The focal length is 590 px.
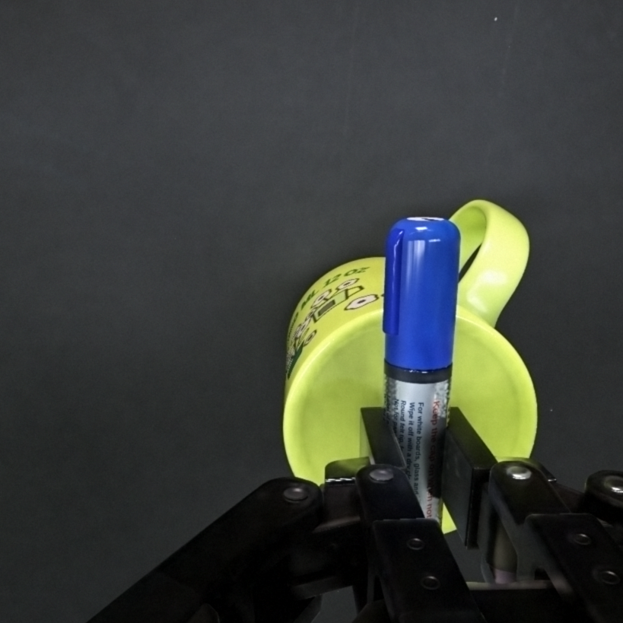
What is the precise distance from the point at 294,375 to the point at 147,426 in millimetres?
130

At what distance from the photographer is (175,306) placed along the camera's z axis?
0.914ft

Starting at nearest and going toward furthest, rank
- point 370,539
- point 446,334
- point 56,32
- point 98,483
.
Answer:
point 370,539
point 446,334
point 56,32
point 98,483

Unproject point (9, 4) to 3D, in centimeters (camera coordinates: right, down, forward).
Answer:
(-12.3, -12.4, 24.9)

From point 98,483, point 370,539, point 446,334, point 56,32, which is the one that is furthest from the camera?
point 98,483

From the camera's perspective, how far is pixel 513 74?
0.849ft

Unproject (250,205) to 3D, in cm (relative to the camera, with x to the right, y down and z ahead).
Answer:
(-2.7, -4.8, 26.9)

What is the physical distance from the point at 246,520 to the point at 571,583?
0.055 metres

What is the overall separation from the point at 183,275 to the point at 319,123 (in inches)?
3.59

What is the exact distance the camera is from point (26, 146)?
0.262m

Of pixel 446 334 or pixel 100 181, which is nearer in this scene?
pixel 446 334

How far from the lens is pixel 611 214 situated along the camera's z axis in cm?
27.3

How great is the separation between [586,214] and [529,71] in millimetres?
68

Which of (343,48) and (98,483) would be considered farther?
(98,483)

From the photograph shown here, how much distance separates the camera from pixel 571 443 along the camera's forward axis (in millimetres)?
299

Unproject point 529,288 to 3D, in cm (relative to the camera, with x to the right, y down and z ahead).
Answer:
(10.3, -1.1, 28.0)

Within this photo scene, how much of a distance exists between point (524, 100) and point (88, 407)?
24.5cm

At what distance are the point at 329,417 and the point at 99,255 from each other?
0.470ft

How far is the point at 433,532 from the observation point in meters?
0.096

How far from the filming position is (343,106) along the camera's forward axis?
260 mm

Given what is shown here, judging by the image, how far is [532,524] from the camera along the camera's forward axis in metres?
0.100

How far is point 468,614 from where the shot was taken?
7.8cm

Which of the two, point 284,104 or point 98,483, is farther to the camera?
point 98,483
